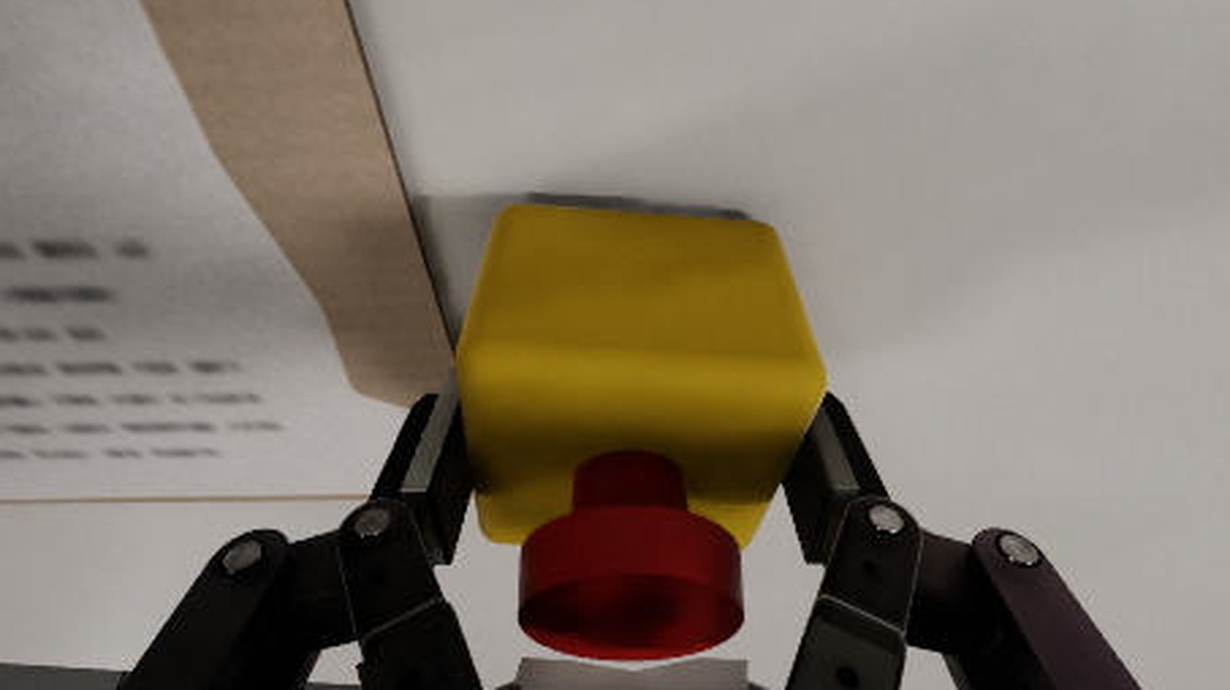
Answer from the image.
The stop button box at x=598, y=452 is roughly 6.6 cm across.
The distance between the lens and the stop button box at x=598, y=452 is 11.7 cm.
